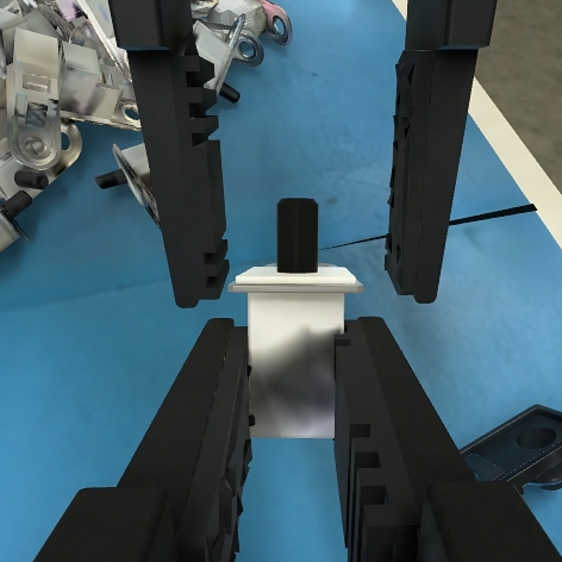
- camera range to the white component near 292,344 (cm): 6.4
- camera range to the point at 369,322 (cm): 6.7
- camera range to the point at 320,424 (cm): 6.5
